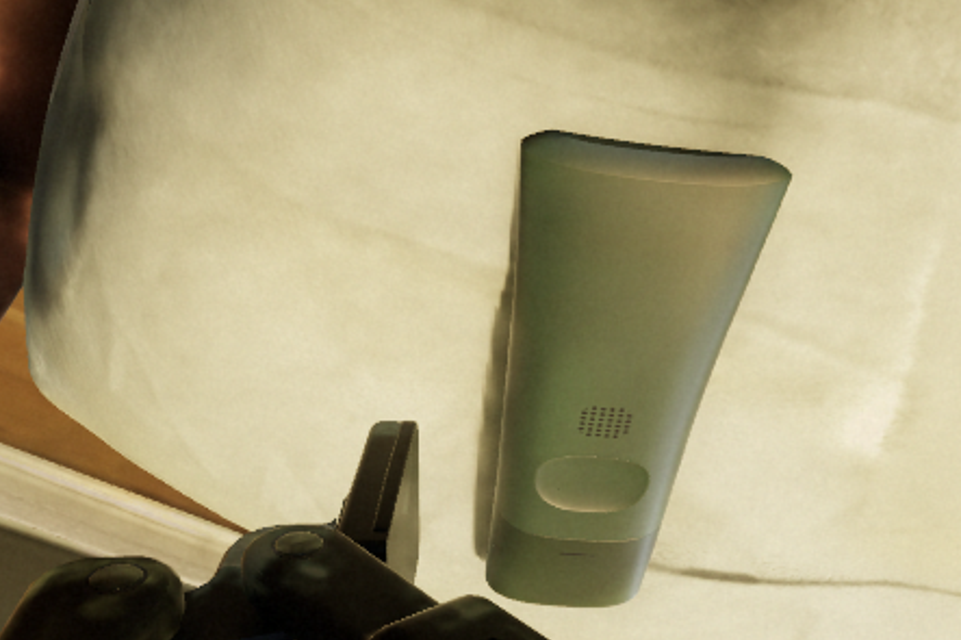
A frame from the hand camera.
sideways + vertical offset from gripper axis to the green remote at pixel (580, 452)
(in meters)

0.015 m left, 0.038 m down

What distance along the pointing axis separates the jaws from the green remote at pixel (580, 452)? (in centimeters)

9.1 cm

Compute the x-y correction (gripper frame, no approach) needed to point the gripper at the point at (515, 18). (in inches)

1.2 in left, 2.5 in up

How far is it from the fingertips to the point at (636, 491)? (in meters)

0.117 m

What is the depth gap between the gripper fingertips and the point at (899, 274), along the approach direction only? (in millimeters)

69 mm

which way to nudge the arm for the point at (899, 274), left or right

Right

